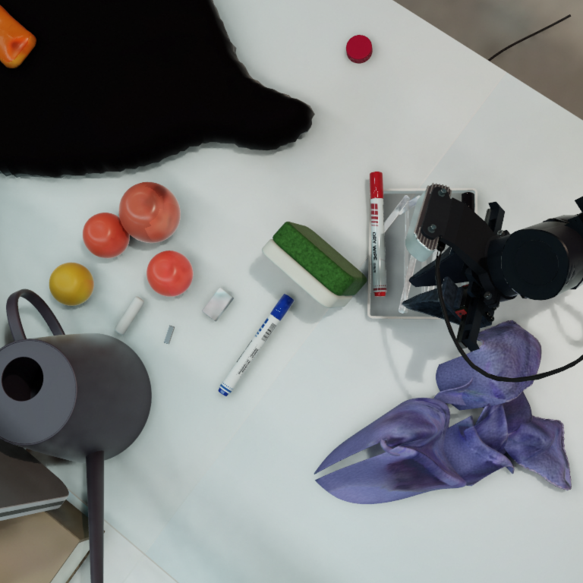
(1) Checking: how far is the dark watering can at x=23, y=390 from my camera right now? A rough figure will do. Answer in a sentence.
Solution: It's roughly 97 centimetres from the lens.
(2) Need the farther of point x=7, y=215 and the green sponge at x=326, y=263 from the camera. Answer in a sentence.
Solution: I'd go with point x=7, y=215.
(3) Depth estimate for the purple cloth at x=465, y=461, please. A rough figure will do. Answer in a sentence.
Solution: It's roughly 90 centimetres from the lens.
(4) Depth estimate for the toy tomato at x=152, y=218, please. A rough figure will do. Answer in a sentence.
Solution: It's roughly 94 centimetres from the lens.
